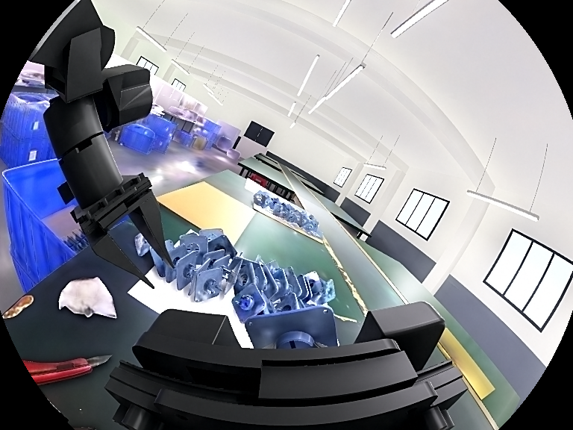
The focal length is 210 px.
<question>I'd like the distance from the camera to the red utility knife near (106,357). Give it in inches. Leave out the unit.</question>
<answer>6</answer>
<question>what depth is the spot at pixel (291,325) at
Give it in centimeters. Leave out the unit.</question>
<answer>13</answer>
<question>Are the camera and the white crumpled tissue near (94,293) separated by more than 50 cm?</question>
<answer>no</answer>
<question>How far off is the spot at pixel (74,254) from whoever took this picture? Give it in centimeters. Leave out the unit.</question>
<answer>29</answer>
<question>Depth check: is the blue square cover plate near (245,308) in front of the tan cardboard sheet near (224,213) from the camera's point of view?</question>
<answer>yes</answer>
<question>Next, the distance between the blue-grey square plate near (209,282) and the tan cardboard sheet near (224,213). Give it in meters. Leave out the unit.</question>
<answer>0.46</answer>
